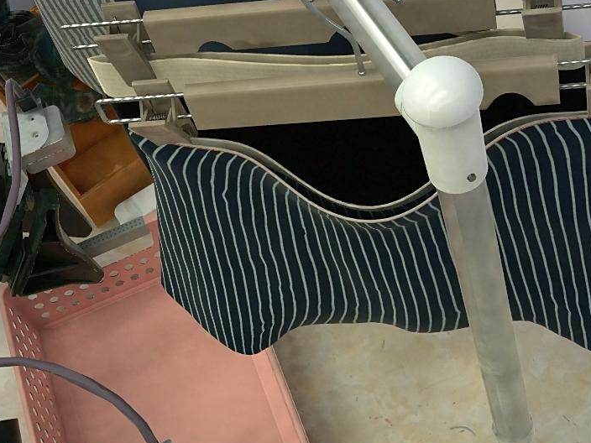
Q: Does the point at 159,405 or the white clothes rack at 457,178 sit farther from the camera?
A: point at 159,405
Q: Work out how far the hanger at 173,24 is from the camera's viewpoint. [inches]
A: 25.8
Q: Need to know the nearer one: the dark blue striped underwear at 331,268 or the point at 577,13.
A: dark blue striped underwear at 331,268
Q: Has the point at 255,277 got more than 60 inches of space between it and the camera? Yes or no?
A: No
Q: depth of the point at 315,338
[inches]
A: 41.9
Q: Estimate the distance between the camera and the point at 324,285. [inches]
A: 30.4
Q: Estimate the distance between the camera and the point at 359,253. [inches]
A: 28.3
Q: How far away from the viewer does the point at 556,147 sit? [inches]
A: 24.9
